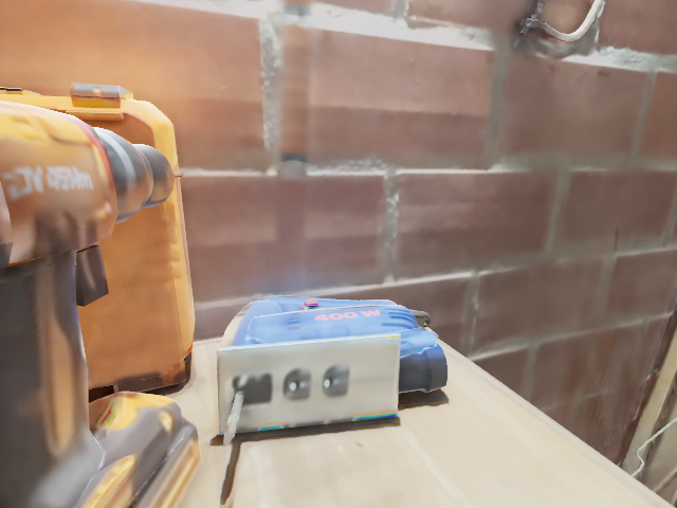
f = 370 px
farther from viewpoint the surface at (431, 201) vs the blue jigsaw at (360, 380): The surface at (431, 201)
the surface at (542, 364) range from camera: 686 millimeters
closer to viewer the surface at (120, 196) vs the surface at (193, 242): The surface at (120, 196)
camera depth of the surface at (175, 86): 362 millimeters
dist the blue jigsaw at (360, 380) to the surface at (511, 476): 121 millimeters
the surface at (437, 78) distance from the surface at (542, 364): 547 millimeters
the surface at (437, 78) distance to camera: 460 millimeters
